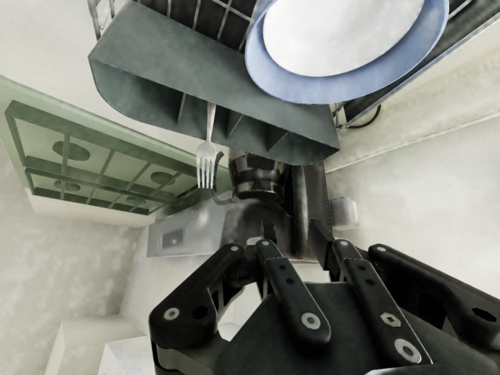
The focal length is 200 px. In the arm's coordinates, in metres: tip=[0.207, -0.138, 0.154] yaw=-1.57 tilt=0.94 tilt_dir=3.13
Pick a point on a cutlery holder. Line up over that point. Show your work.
Cutlery holder: at (148, 85)
Where the gripper would land: (281, 58)
Error right in the image ≈ -0.171 m
Error up in the image ≈ -0.029 m
Image right, in the arm's axes = (cos(yaw), sin(yaw)) = (cos(-1.57), sin(-1.57)) = (0.001, -1.000)
Image up, in the arm's axes = (-sin(yaw), cos(yaw)) = (1.000, 0.001)
Move = error right × image right + error up × image up = -0.171 × (0.001, -1.000) + (-0.029) × (1.000, 0.001) = (-0.029, 0.171) m
Target = tip + move = (0.207, -0.138) + (-0.029, 0.171) = (0.178, 0.033) m
Distance to move = √((-0.029)² + 0.171²) = 0.173 m
Already lined up (within 0.02 m)? 0.173 ≥ 0.02, so no
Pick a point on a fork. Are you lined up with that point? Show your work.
Fork: at (209, 151)
Where the gripper would land: (281, 58)
Error right in the image ≈ -0.094 m
Error up in the image ≈ -0.084 m
Image right, in the arm's axes = (cos(yaw), sin(yaw)) = (cos(-1.57), sin(-1.57)) = (0.001, -1.000)
Image up, in the arm's axes = (-sin(yaw), cos(yaw)) = (1.000, 0.001)
Move = error right × image right + error up × image up = -0.094 × (0.001, -1.000) + (-0.084) × (1.000, 0.001) = (-0.084, 0.094) m
Target = tip + move = (0.207, -0.138) + (-0.084, 0.094) = (0.123, -0.044) m
Distance to move = √((-0.084)² + 0.094²) = 0.126 m
Lined up (within 0.02 m)? 0.126 ≥ 0.02, so no
